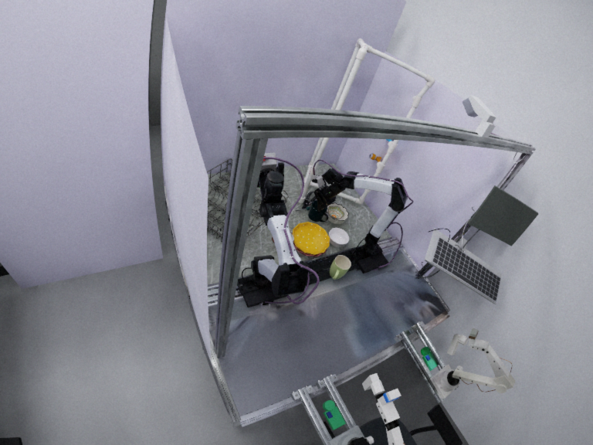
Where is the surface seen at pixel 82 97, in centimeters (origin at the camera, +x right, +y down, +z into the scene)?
(-92.7, -53.9, 91.3)

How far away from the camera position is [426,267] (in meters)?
1.429

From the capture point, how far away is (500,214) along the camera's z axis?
0.977 metres

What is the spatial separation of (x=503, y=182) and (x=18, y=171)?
224.0 cm

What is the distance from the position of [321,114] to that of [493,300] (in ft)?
4.189

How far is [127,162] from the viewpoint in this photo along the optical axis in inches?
50.38

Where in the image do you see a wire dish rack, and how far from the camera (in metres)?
[218,233], 1.321 metres

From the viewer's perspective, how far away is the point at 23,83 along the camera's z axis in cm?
69.2

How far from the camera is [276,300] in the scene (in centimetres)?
118.1

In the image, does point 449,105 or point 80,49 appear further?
point 449,105

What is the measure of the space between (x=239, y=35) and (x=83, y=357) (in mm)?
2008

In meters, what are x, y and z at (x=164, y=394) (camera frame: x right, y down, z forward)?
(-0.780, 1.012, 1.351)

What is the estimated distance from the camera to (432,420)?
0.995 metres

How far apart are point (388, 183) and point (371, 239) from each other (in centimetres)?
31.7

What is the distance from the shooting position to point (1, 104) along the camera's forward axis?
674mm

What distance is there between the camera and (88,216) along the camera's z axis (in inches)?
53.81

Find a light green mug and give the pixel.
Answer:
[342, 264]

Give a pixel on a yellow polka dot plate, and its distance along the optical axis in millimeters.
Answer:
[303, 234], 1442 millimeters

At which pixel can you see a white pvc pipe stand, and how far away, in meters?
(360, 52), 0.997 meters

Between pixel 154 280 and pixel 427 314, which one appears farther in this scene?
pixel 154 280

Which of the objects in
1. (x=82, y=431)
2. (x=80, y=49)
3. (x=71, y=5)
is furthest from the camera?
(x=82, y=431)
